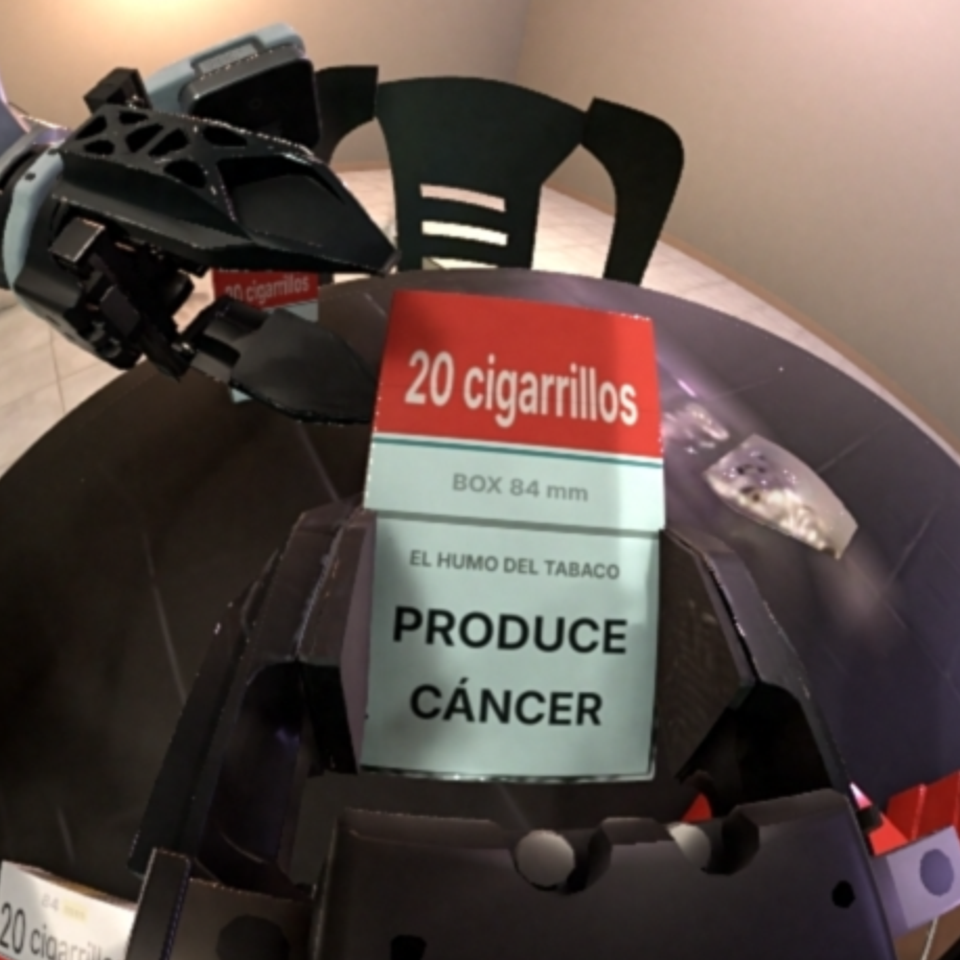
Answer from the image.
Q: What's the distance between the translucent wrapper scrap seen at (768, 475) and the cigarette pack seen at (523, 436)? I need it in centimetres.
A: 27.9
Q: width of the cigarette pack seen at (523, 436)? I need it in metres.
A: 0.050
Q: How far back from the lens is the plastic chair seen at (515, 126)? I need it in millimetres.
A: 602
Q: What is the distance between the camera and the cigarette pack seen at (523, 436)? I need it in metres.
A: 0.095
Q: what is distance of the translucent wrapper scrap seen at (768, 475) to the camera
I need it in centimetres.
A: 30.1
